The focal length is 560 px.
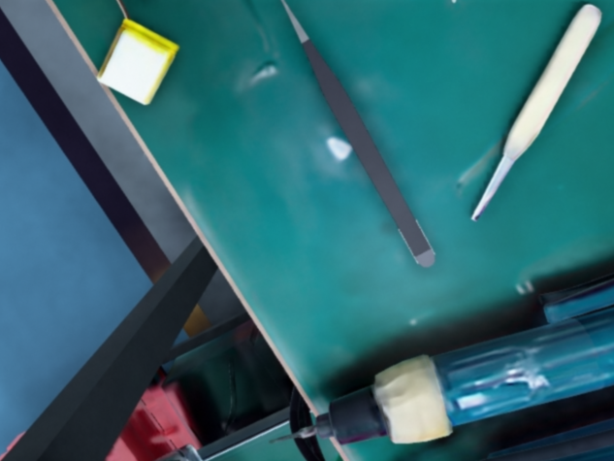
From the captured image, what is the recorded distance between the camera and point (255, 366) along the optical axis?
0.92m

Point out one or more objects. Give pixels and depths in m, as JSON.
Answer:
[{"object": "blue electric screwdriver", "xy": [442, 381], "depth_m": 0.236}, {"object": "wired battery", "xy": [123, 71], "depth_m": 0.233}, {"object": "black pointed tweezers", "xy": [415, 235], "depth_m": 0.248}]

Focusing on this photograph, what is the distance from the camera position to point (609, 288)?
0.23 m

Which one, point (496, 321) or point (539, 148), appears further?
point (496, 321)

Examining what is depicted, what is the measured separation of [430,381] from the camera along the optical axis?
23.5 cm

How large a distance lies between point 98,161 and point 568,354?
36.45 inches

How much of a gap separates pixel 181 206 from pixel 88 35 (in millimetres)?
81

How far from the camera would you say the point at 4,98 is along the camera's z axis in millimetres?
978

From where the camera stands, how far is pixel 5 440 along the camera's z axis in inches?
45.23

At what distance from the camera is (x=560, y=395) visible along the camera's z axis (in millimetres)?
233

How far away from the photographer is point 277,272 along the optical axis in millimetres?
258

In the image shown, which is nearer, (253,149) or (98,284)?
(253,149)

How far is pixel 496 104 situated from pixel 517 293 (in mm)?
87

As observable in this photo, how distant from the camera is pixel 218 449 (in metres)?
0.58

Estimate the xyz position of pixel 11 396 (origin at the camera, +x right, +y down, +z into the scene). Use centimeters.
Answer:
(-59.5, 33.4, 112.3)

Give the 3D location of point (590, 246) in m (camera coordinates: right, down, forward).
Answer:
(0.128, 0.007, 0.251)

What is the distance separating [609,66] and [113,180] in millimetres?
910
